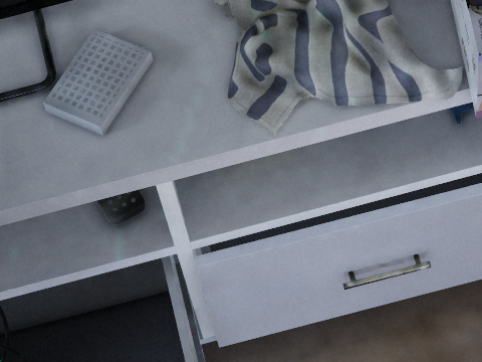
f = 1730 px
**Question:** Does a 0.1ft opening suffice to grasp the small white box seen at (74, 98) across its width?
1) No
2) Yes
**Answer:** 1)

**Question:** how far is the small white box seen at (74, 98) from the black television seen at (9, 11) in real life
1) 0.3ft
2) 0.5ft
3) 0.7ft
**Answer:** 2)

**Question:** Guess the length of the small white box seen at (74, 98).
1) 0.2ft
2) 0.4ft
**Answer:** 2)

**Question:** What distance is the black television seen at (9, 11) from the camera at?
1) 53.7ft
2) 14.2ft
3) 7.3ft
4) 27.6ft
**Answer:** 3)

